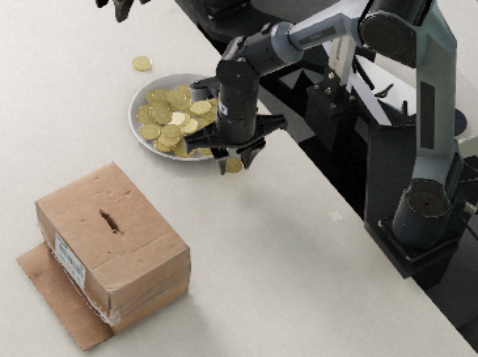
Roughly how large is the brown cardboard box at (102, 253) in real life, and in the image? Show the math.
Real size ~ 22.5 cm
Edge pixels: (55, 189), (147, 315)
Apparent size = sqrt((147 - 55)**2 + (315 - 189)**2) = 156 px
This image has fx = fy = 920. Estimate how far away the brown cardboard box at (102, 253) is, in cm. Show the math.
Depth = focal length * real size / apparent size = 920 * 22.5 / 156 = 132.7 cm
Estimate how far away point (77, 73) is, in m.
1.63
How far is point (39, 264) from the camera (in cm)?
137.5
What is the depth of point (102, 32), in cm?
169.6
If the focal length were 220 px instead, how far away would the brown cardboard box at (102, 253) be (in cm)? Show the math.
Depth = focal length * real size / apparent size = 220 * 22.5 / 156 = 31.7 cm
